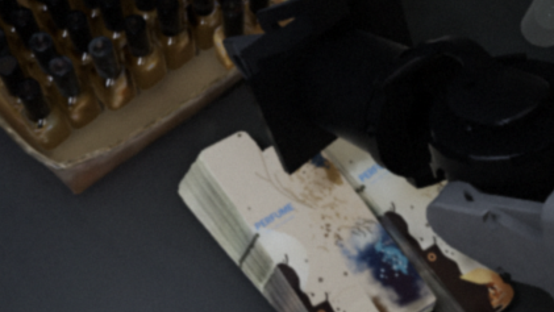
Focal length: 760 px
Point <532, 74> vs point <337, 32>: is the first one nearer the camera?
Yes.
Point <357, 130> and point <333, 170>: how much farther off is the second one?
Around 0.117 m.
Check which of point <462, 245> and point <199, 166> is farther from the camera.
Point <199, 166>.
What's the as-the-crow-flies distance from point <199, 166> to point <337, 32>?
Around 0.142 m.
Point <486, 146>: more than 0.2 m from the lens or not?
Yes.
